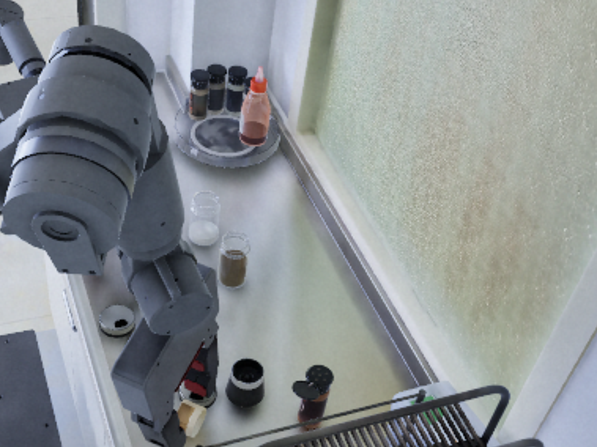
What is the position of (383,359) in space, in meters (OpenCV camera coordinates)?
(0.140, 0.225, 1.407)

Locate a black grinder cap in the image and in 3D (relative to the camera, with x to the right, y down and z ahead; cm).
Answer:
[244,381], at (-8.2, 24.1, 129.5)

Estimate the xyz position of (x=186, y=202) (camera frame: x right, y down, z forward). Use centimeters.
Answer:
(-21.2, -4.0, 163.2)

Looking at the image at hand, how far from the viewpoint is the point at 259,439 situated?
1.261m

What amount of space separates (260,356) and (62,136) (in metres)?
0.890

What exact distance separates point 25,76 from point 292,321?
0.614 metres

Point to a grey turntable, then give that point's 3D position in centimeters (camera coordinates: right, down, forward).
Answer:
(203, 142), at (-19.1, -16.3, 174.6)

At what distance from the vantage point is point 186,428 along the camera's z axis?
4.013ft

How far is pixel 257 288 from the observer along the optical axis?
148.9cm

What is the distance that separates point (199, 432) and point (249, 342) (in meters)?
0.193

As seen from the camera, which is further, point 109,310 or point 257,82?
point 257,82

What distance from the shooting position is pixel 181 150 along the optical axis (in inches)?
68.75

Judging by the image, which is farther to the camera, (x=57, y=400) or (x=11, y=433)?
(x=57, y=400)

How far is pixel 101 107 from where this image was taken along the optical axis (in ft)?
1.800

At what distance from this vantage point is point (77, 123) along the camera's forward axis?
0.544 m

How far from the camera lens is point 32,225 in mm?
540

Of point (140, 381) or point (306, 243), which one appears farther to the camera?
point (306, 243)

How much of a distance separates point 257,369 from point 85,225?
2.641 feet

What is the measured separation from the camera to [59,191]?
0.515 m
